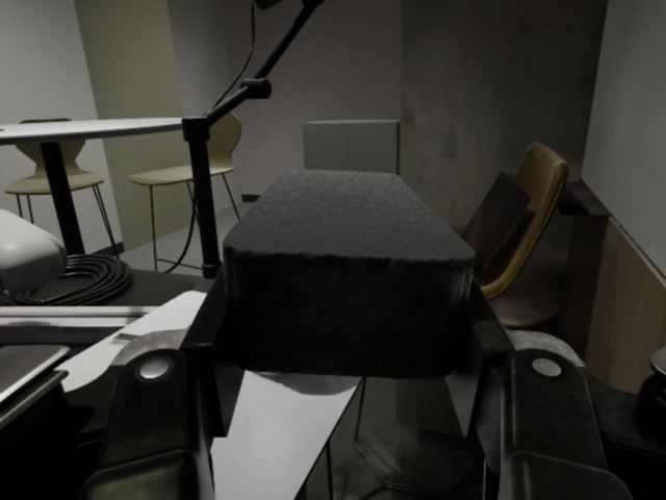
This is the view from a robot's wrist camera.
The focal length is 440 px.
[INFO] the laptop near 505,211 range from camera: 0.93 metres
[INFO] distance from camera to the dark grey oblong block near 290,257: 0.08 metres
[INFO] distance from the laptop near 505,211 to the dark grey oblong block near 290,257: 0.93 metres
